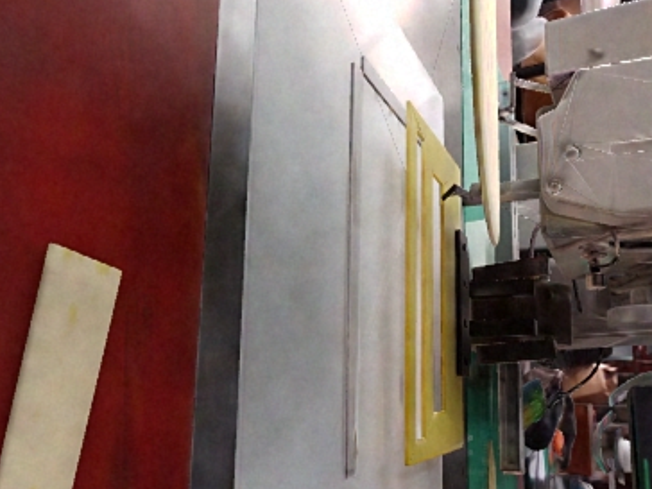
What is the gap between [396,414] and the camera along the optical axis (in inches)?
14.85

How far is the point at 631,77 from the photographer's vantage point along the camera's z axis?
35.1 centimetres

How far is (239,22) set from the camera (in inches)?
10.78

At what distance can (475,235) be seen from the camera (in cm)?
63.9

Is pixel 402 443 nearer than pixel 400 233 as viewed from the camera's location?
Yes

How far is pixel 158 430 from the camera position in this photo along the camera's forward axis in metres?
0.199

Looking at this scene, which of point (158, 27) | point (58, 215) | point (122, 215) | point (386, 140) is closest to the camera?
point (58, 215)

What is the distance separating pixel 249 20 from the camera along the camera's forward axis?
0.924 feet

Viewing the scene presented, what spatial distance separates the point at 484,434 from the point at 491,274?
0.774 feet

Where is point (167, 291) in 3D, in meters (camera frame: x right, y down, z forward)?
(-0.058, 0.019, 0.213)

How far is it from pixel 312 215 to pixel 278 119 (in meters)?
0.053

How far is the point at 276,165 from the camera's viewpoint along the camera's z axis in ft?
0.925

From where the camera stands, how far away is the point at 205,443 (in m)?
0.217

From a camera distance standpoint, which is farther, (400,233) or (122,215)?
(400,233)

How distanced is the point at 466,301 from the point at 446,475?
166mm

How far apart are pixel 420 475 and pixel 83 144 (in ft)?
1.114

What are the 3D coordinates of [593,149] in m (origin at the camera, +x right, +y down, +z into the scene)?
(0.182, -0.063, 0.349)
